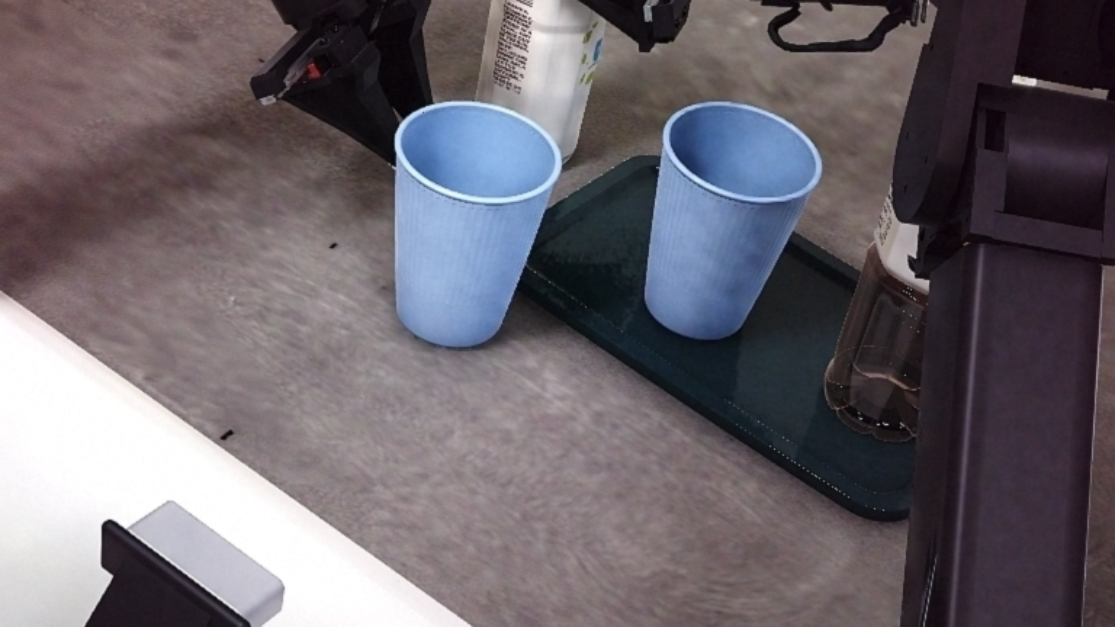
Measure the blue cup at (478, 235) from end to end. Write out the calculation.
Actual size ≈ 12.4 cm
Edges: (478, 101), (478, 343)
Size in pixels = 343 - 101 = 242 px
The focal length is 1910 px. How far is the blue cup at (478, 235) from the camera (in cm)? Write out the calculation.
Distance from the camera = focal length × actual size / size in pixels = 1910 × 12.4 / 242 = 97.9 cm
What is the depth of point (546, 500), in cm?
91.1
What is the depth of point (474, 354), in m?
0.981
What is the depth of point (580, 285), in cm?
102.9
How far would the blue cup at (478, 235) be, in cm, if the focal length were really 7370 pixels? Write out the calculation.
Distance from the camera = focal length × actual size / size in pixels = 7370 × 12.4 / 242 = 377.6 cm
